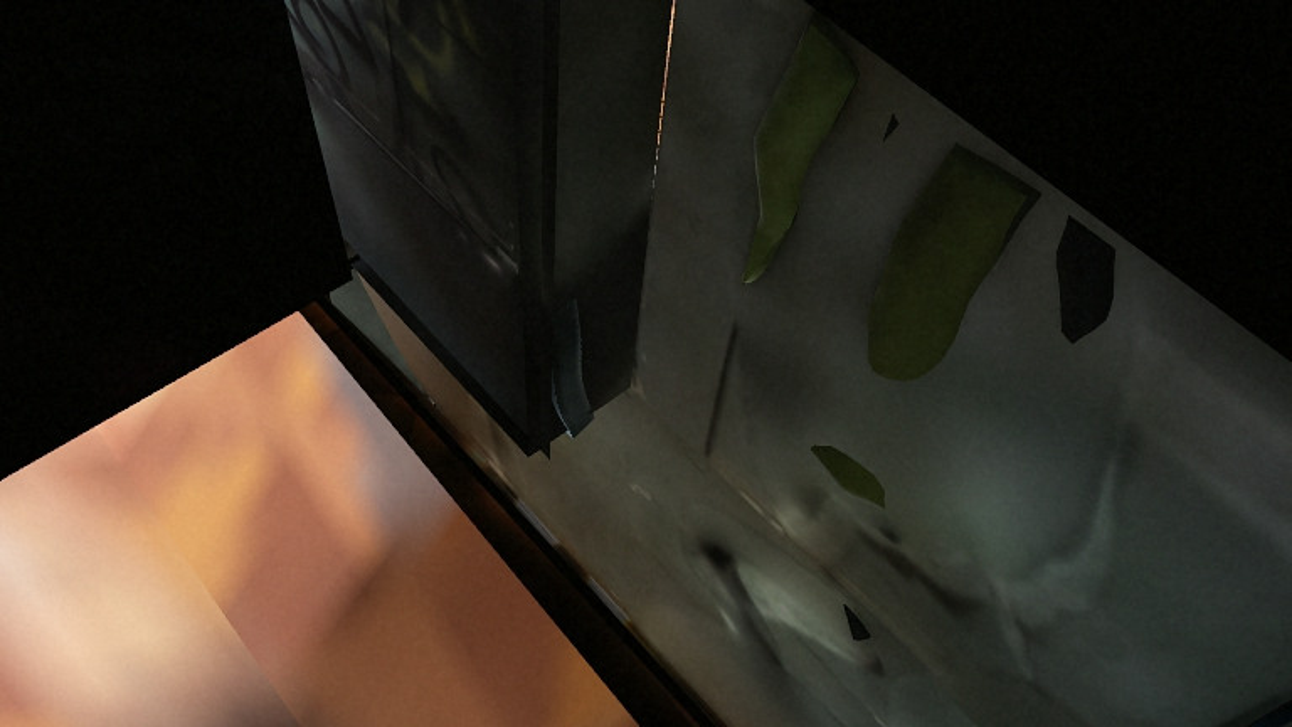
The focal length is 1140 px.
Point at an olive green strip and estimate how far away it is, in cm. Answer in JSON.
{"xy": [905, 340], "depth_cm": 91.2}
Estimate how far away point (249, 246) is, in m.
1.316
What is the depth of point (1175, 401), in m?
0.736
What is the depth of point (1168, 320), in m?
0.704
